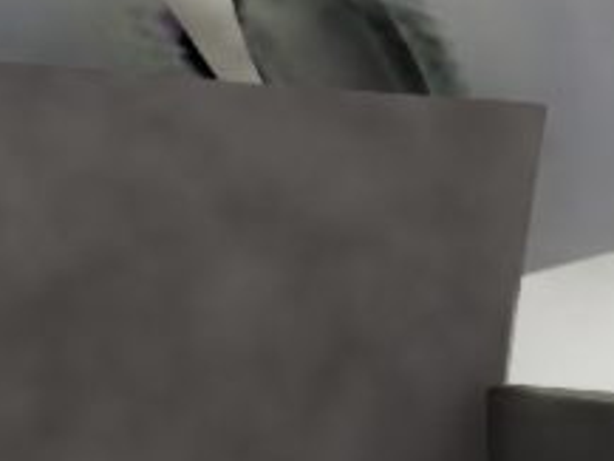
Measured from the camera, point column 72, row 123 is 7.7 centimeters away.
The estimated depth of point column 114, row 230 from the camera is 7.5 centimeters.
The distance separating point column 315, row 134 and point column 471, row 15 is roughly 4.6 centimeters.
In this image, the depth of point column 83, row 156 is roughly 7.6 centimeters.
From the look of it, point column 165, row 125 is 7.7 centimeters from the camera.
From the look of it, point column 315, row 134 is 7.9 centimeters from the camera.
